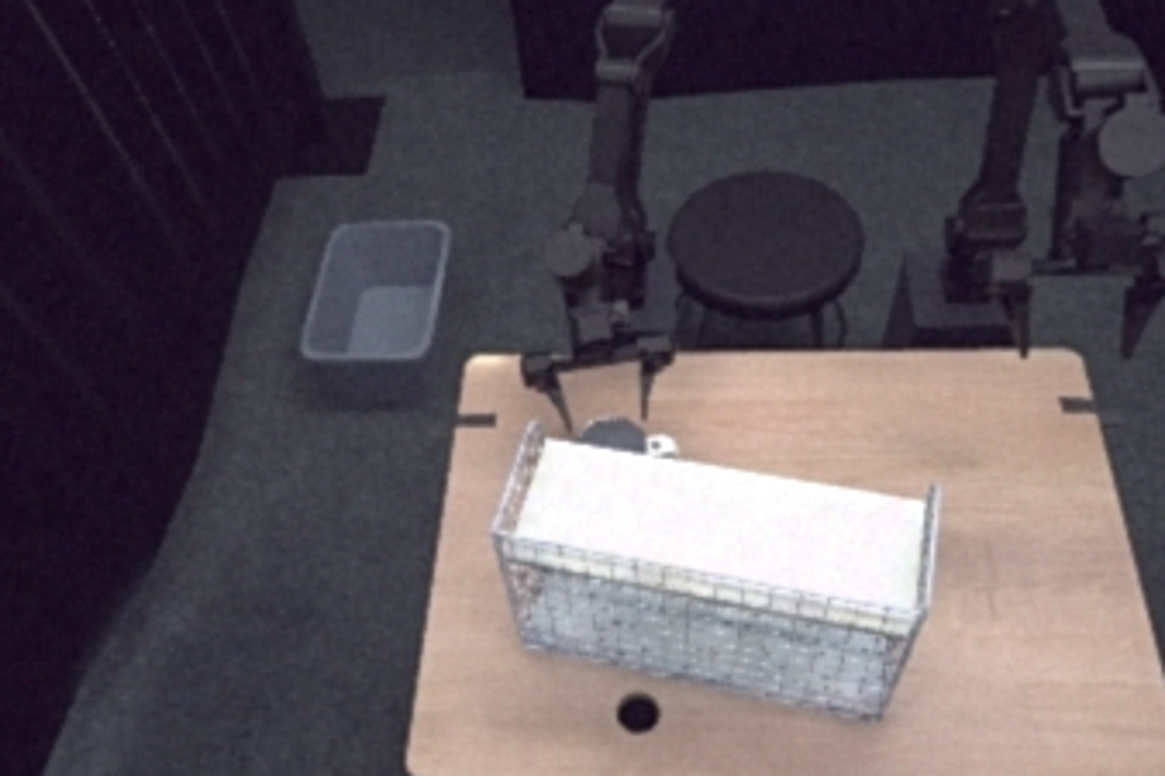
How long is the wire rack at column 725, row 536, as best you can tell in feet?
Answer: 1.4 ft
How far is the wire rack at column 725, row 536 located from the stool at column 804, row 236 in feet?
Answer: 3.2 ft
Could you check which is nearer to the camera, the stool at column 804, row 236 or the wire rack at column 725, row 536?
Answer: the wire rack
